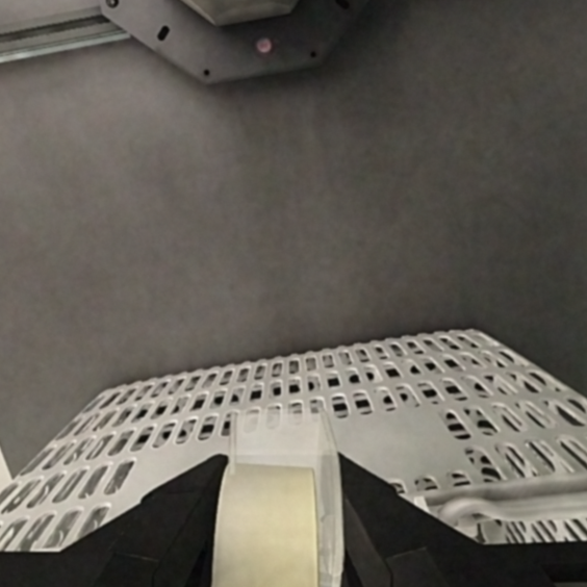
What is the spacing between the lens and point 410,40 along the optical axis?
1.244ft

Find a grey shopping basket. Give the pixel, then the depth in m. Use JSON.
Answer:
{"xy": [381, 443], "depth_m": 0.300}

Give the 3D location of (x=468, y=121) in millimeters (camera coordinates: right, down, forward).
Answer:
(146, -144, 404)

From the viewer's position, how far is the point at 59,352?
471mm

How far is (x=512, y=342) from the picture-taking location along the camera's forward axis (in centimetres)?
48.0

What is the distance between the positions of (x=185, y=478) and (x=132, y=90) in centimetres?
35.6

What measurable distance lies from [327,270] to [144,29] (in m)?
0.244

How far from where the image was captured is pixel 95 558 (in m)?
0.063

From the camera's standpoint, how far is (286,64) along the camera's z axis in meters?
0.348

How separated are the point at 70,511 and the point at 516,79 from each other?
443mm

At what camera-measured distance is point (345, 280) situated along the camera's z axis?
1.484 feet

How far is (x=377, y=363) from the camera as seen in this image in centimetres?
40.6

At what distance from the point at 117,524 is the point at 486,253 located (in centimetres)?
41.5

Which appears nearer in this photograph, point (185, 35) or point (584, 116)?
point (185, 35)

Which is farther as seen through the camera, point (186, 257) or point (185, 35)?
point (186, 257)

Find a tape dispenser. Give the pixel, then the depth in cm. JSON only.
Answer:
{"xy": [292, 577], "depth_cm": 9.8}

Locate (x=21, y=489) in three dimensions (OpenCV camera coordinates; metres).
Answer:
(-0.176, 0.126, 0.325)

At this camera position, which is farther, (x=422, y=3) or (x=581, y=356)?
(x=581, y=356)

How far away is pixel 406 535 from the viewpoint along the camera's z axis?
0.300 ft
